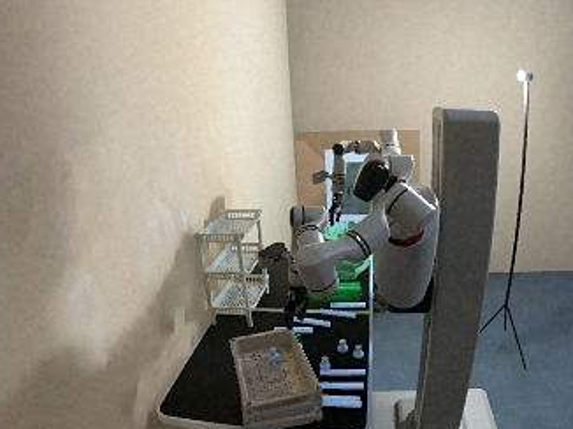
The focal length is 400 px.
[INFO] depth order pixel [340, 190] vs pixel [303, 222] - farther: pixel [340, 190]
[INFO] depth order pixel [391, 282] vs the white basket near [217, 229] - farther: the white basket near [217, 229]
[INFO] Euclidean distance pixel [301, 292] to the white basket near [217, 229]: 54.0 centimeters
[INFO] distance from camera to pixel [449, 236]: 101.4 centimeters
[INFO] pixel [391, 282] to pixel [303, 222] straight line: 30.5 centimeters
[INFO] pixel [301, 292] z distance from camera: 106.3 centimeters
